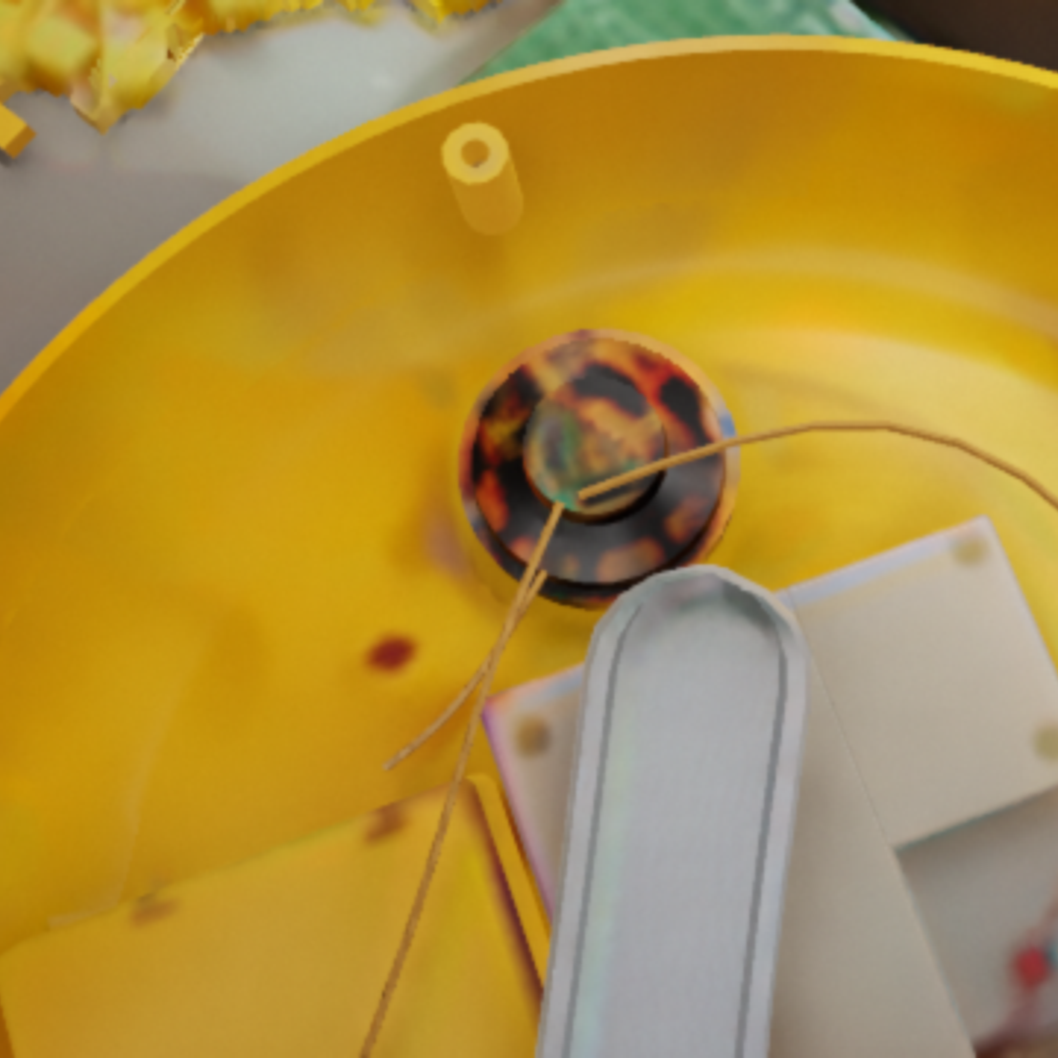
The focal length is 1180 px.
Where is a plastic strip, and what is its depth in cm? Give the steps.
Location: (665, 683)
Endpoints: (567, 803), (793, 831)
Apparent size = sqrt((793 - 567)^2 + (831 - 803)^2) = 228 px
Physical size: about 2.0 cm
Depth = focal length * physical size / apparent size = 1180 * 2.0 / 228 = 10.4 cm
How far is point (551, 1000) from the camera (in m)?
0.10
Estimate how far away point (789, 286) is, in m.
0.14
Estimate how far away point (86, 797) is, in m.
0.13
